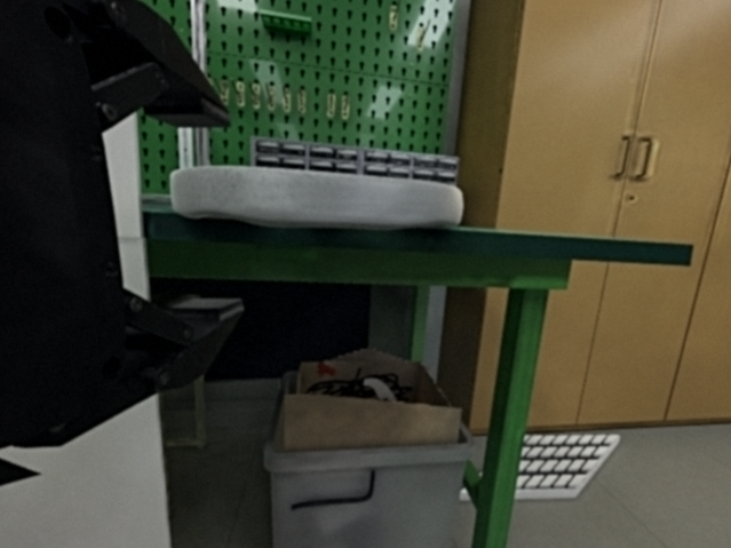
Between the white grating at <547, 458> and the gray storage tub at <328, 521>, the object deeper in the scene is the white grating.
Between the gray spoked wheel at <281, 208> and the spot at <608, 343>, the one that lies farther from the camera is the spot at <608, 343>.
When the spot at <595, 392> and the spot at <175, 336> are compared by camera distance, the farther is the spot at <595, 392>.
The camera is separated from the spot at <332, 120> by 109.8 centimeters.
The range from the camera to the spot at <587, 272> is 117.9 centimeters.
